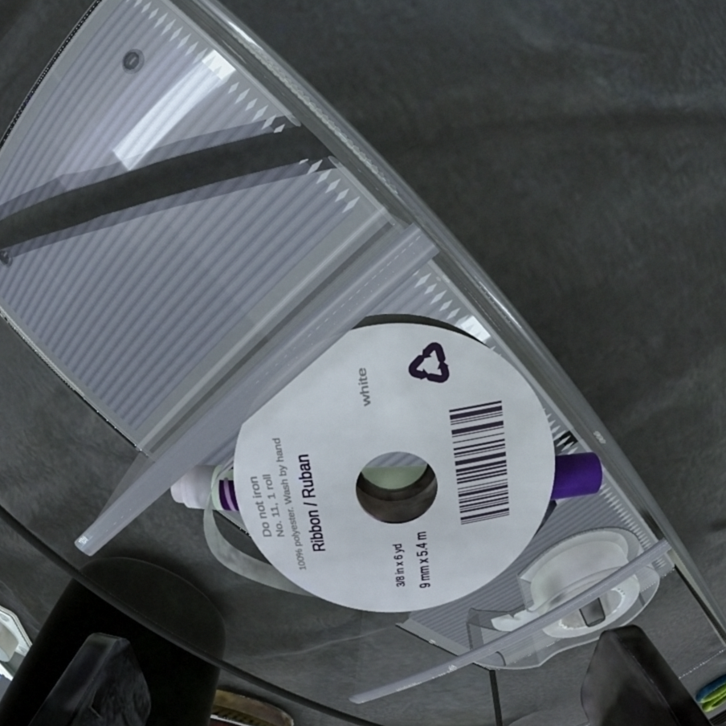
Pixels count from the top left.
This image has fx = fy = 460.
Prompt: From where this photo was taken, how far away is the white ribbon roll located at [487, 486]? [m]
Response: 0.112 meters.

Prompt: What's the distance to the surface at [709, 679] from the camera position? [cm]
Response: 28.1 centimeters.

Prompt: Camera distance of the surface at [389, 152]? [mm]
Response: 106 millimeters.

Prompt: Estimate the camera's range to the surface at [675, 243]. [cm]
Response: 11.6 centimeters.

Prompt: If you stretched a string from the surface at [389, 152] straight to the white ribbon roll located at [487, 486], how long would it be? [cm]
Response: 8.7 centimeters.

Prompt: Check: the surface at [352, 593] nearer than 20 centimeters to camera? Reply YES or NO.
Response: YES.

